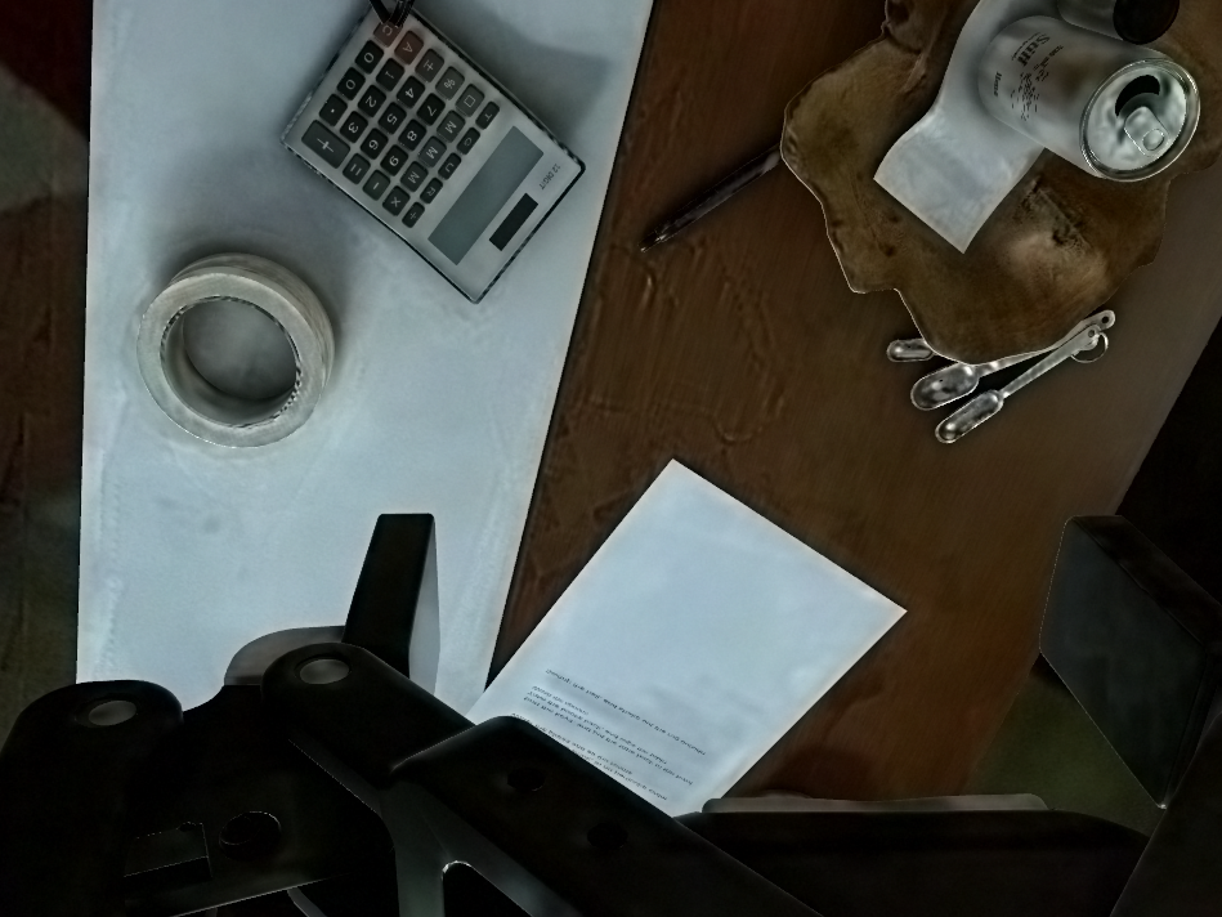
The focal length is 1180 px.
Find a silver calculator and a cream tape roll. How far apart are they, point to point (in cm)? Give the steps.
Silver calculator: pixel (407, 112), depth ≈ 65.9 cm
Cream tape roll: pixel (263, 421), depth ≈ 72.3 cm
Offset across the image ≈ 19.1 cm
Depth offset = 72.3 - 65.9 = 6.4 cm
Straight-line distance = sqrt(offset across the image^2 + depth offset^2) = sqrt(19.1^2 + 6.4^2) = 20.1 cm
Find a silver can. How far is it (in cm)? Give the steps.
Location: (1114, 85)
Edge pixels: (1067, 160), (1107, 36)
Size in pixels = sqrt((1107 - 1067)^2 + (160 - 36)^2) = 130 px
True size ≈ 6.1 cm
Depth = focal length * true size / size in pixels = 1180 * 6.1 / 130 = 55.4 cm
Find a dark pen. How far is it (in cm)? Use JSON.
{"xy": [773, 153], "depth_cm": 68.0}
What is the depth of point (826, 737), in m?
0.920
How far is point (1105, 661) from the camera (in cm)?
14.8
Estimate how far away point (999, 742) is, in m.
1.449
